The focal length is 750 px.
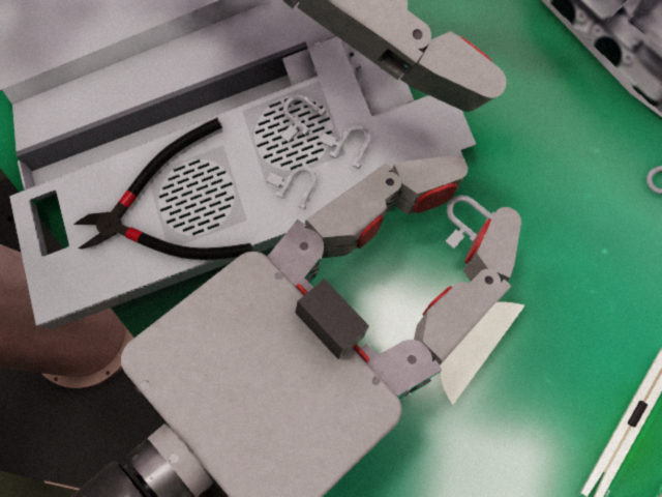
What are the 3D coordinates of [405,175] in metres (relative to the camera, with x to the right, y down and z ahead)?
(0.052, -0.051, 0.522)

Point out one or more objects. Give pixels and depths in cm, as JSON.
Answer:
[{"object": "cutting pliers", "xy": [113, 223], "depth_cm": 62.2}, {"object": "grey hook", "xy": [453, 240], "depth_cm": 55.2}, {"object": "utility knife", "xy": [628, 425], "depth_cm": 55.7}]

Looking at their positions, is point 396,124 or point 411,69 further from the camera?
point 396,124

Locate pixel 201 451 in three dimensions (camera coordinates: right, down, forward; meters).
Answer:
(-0.075, 0.117, 0.432)

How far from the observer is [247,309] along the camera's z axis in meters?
0.469

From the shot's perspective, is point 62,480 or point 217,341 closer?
point 217,341

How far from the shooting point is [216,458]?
432mm

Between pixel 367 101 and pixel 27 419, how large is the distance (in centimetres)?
88.4

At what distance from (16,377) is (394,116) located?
904 mm

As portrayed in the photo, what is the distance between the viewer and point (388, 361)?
46.7 cm

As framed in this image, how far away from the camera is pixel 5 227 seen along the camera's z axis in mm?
1303

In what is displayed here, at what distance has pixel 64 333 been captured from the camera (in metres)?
1.032

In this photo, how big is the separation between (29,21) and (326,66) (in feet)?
0.937

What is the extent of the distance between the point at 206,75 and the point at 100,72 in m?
0.101

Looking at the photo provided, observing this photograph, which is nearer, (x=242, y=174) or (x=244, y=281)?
(x=244, y=281)

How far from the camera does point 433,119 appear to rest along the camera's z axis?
0.604m

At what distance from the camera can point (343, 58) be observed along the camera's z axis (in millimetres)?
630

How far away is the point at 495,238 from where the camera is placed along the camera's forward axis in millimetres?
511
